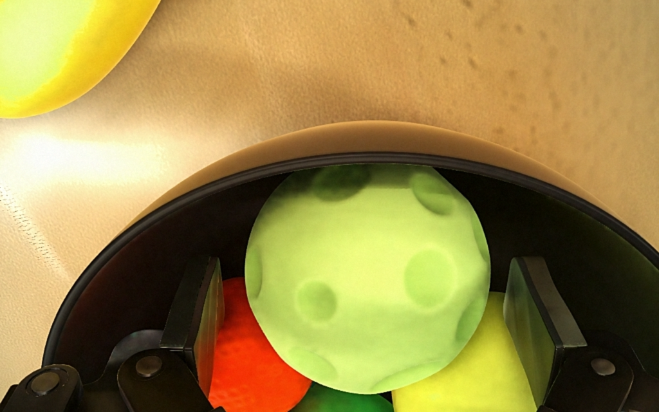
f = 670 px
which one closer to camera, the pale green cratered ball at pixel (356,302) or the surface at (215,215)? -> The pale green cratered ball at pixel (356,302)
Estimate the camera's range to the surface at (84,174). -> 210 millimeters
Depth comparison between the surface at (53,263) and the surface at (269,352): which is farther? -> The surface at (53,263)
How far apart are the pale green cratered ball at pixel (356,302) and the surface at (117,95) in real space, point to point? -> 98 millimeters
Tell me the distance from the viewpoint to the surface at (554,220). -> 194 millimeters
